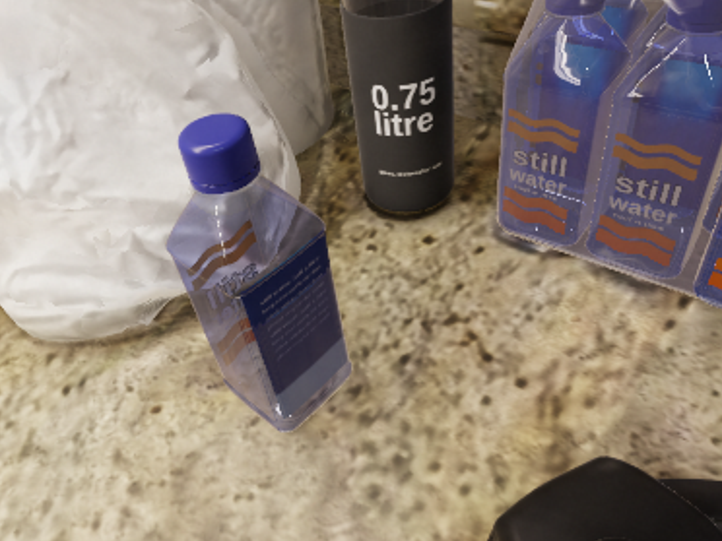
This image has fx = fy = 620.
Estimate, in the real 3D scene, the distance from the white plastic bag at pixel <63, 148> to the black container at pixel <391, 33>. around 21.0 cm
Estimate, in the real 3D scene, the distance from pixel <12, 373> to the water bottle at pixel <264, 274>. around 24.4 cm
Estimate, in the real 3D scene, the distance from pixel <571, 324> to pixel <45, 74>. around 35.8 cm
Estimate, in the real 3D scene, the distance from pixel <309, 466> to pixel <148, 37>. around 27.9 cm
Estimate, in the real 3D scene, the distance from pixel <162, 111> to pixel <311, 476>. around 23.1 cm
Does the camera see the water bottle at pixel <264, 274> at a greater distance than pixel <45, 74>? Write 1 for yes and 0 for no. 0
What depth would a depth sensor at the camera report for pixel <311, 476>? around 33.7 cm
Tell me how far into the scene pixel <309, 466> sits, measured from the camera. around 34.1 cm
